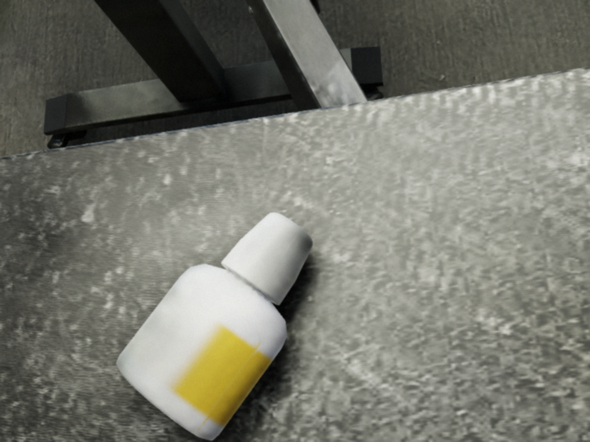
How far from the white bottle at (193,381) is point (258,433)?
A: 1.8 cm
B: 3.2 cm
B
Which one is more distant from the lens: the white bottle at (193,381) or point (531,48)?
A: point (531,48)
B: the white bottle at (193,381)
A
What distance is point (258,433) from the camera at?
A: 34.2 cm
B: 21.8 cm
B
